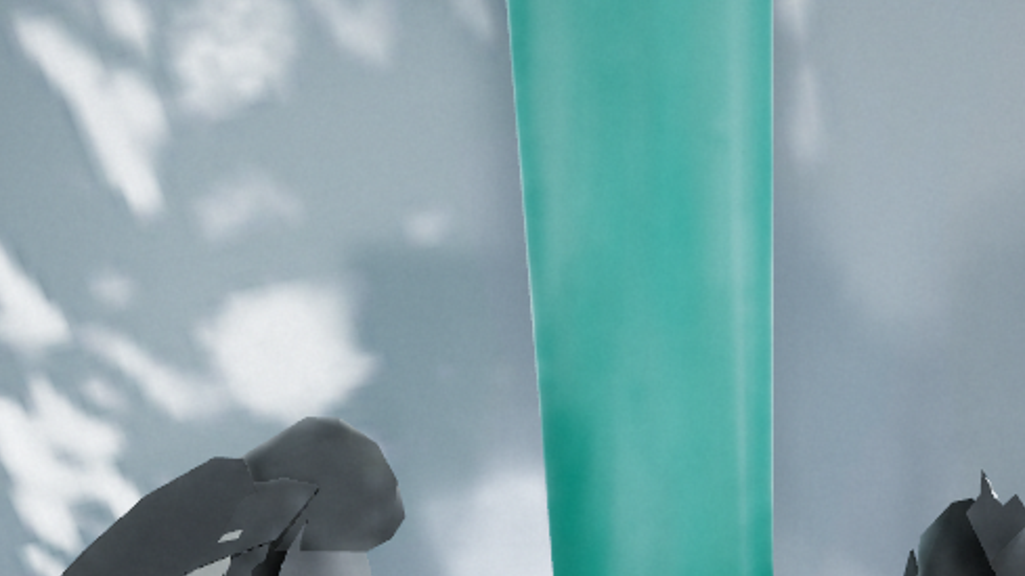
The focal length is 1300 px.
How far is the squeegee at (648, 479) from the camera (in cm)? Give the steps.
True size ~ 2.0 cm
Edge pixels: (545, 480), (773, 479)
Apparent size = sqrt((773 - 545)**2 + (480 - 479)**2) = 228 px
Distance = focal length * true size / apparent size = 1300 * 2.0 / 228 = 11.4 cm
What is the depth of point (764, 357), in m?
0.111
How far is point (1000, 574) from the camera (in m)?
0.111
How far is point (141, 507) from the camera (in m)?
0.096
